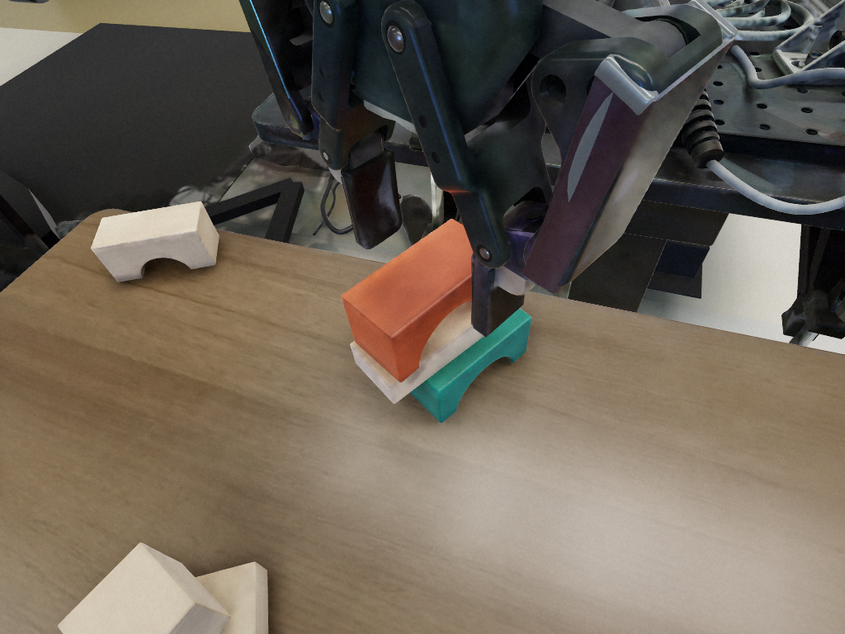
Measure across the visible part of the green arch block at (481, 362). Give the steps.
True size ≈ 6.3 cm
Opposite edges: (425, 407), (530, 324)
Size in the image = √((530 − 425)² + (407 − 324)²) = 134 px
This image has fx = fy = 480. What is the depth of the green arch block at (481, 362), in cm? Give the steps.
Distance = focal length × true size / size in the image = 480 × 6.3 / 134 = 22.6 cm
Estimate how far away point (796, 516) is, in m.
0.191
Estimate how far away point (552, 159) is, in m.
0.314
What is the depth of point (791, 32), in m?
0.344
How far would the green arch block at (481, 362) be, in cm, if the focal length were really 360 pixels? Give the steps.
Distance = focal length × true size / size in the image = 360 × 6.3 / 134 = 16.9 cm
